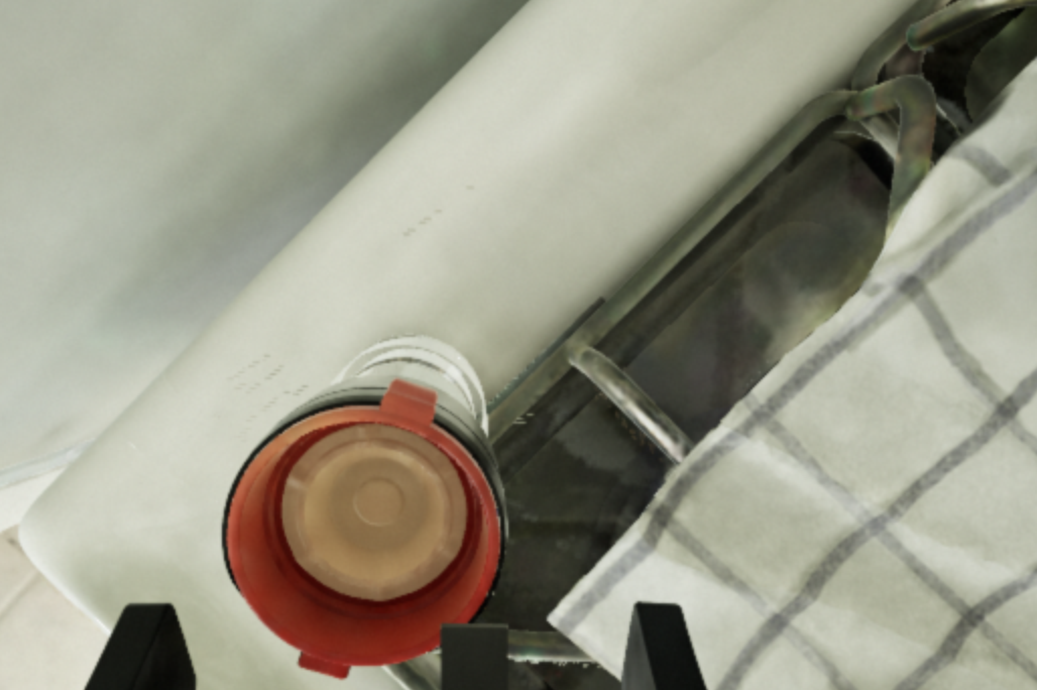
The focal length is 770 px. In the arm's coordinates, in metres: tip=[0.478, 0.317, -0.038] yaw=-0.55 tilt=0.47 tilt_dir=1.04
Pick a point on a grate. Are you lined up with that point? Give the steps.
Grate: pixel (880, 124)
Going straight down, the gripper lands at: (417, 577)
Error right in the picture ≈ 0.122 m
Error up in the picture ≈ 0.101 m
Picture right, in the arm's axes = (cos(yaw), sin(yaw)) = (cos(-0.55), sin(-0.55)) = (0.853, -0.523)
Picture up, in the arm's axes = (-sin(yaw), cos(yaw)) = (0.523, 0.853)
Move = error right * picture right + error up * picture up = 0.122 * (0.853, -0.523) + 0.101 * (0.523, 0.853) = (0.157, 0.022) m
Goal = tip + move = (0.478, 0.317) + (0.157, 0.022) = (0.635, 0.339) m
Length of the move = sqrt(0.157^2 + 0.022^2) = 0.159 m
Lined up (within 0.02 m)? 0.159 >= 0.02, so no
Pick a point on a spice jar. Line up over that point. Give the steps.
Spice jar: pixel (386, 469)
Going straight down, the gripper lands at: (417, 577)
Error right in the picture ≈ -0.004 m
Error up in the picture ≈ 0.023 m
Picture right, in the arm's axes = (cos(yaw), sin(yaw)) = (cos(-0.55), sin(-0.55)) = (0.853, -0.523)
Picture up, in the arm's axes = (-sin(yaw), cos(yaw)) = (0.523, 0.853)
Move = error right * picture right + error up * picture up = -0.004 * (0.853, -0.523) + 0.023 * (0.523, 0.853) = (0.009, 0.022) m
Goal = tip + move = (0.478, 0.317) + (0.009, 0.022) = (0.487, 0.339) m
Length of the move = sqrt(0.009^2 + 0.022^2) = 0.024 m
Lined up before moving (within 0.02 m)? 0.024 >= 0.02, so no
